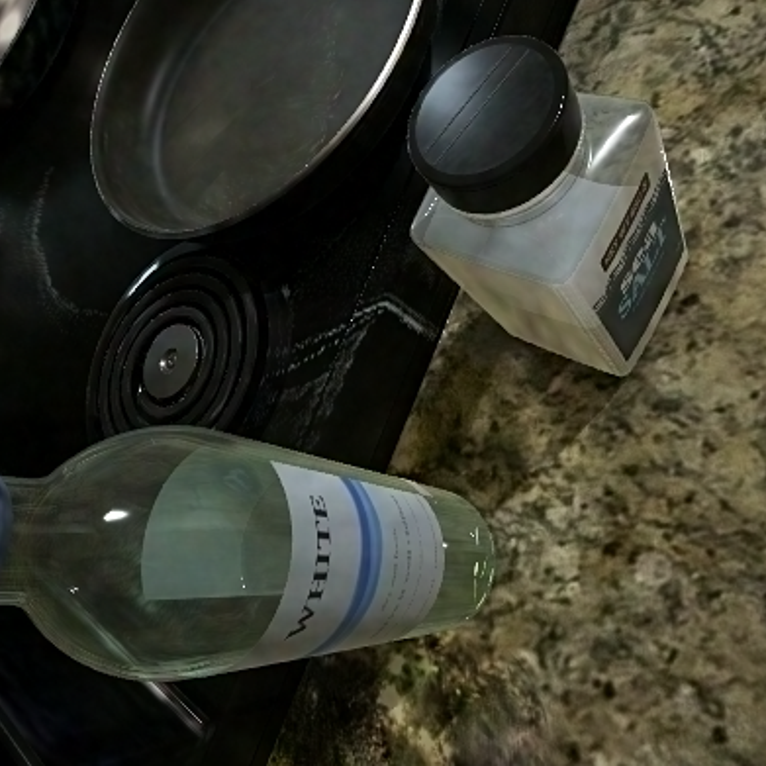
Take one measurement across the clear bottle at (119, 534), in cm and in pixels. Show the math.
Physical size ~ 6.4 cm
Endpoints: (119, 432), (119, 677)
Apparent size = 677 - 432 = 245 px
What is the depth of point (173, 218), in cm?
43.6
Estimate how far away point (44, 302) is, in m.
0.528
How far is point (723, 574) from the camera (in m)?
0.274
